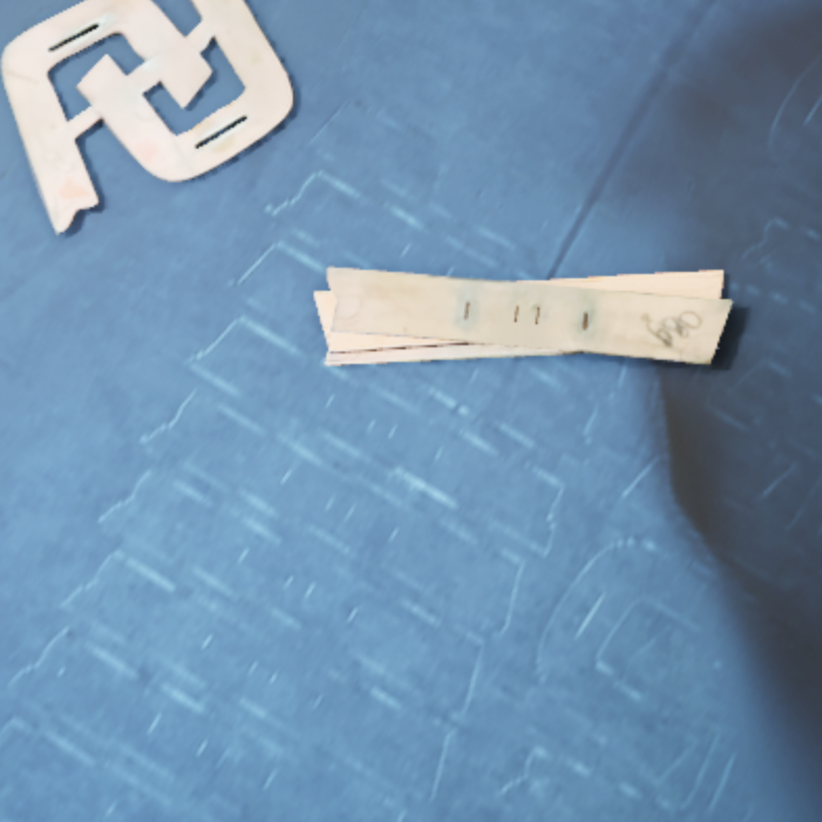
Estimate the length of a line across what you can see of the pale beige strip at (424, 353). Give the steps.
Real size ≈ 10.1 cm
Edges: (326, 358), (537, 348)
Size in pixels = sqrt((537 - 326)^2 + (358 - 348)^2) = 211 px
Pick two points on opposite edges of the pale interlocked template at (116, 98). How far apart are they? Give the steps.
Real size ≈ 12.9 cm
Edges: (21, 138), (265, 36)
Size in pixels = sqrt((265 - 21)^2 + (138 - 36)^2) = 264 px
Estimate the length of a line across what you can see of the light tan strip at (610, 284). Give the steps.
Real size ≈ 9.2 cm
Edges: (533, 284), (721, 284)
Size in pixels = 721 - 533 = 188 px
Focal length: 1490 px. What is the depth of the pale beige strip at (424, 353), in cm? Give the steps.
Depth = focal length * real size / size in pixels = 1490 * 10.1 / 211 = 71.3 cm
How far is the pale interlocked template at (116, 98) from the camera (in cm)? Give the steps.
Depth = focal length * real size / size in pixels = 1490 * 12.9 / 264 = 72.8 cm
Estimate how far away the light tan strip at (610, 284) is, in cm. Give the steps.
Depth = focal length * real size / size in pixels = 1490 * 9.2 / 188 = 72.9 cm
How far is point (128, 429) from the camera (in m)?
0.702
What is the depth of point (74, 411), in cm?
70.3
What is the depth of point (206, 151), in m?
0.735
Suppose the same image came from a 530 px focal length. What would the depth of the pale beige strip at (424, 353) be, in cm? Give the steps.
Depth = focal length * real size / size in pixels = 530 * 10.1 / 211 = 25.4 cm
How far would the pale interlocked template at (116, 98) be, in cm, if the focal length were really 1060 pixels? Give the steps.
Depth = focal length * real size / size in pixels = 1060 * 12.9 / 264 = 51.8 cm
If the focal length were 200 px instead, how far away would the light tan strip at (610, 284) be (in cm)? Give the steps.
Depth = focal length * real size / size in pixels = 200 * 9.2 / 188 = 9.8 cm
